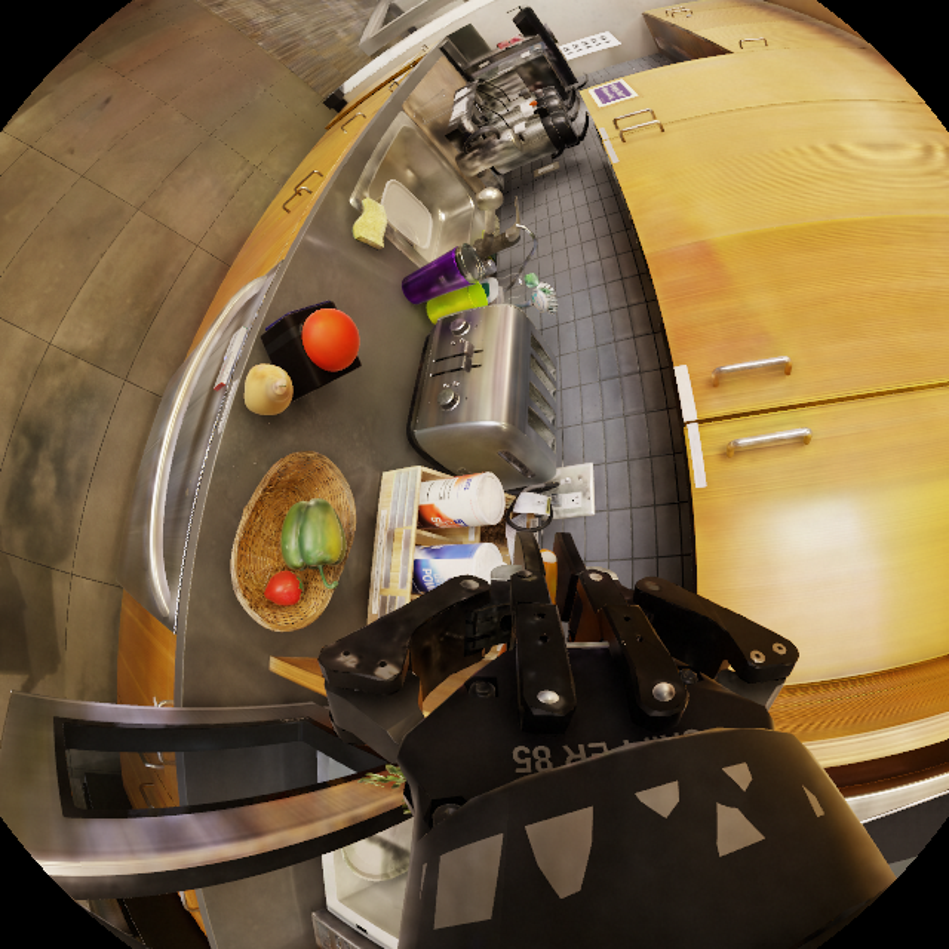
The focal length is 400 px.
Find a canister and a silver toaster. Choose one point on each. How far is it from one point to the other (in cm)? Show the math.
Canister: pixel (454, 496), depth ≈ 57.0 cm
Silver toaster: pixel (466, 366), depth ≈ 67.3 cm
Gap in the image plane ≈ 21.5 cm
Depth gap = 67.3 - 57.0 = 10.3 cm
Distance = √(gap in the image plane² + depth gap²) = √(21.5² + 10.3²) = 23.8 cm
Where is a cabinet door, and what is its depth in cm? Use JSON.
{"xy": [751, 288], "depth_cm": 41.6}
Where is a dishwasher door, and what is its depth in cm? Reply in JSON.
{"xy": [184, 466], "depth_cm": 49.9}
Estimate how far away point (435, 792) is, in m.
0.05
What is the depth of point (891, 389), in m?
0.28
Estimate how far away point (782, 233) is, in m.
0.40
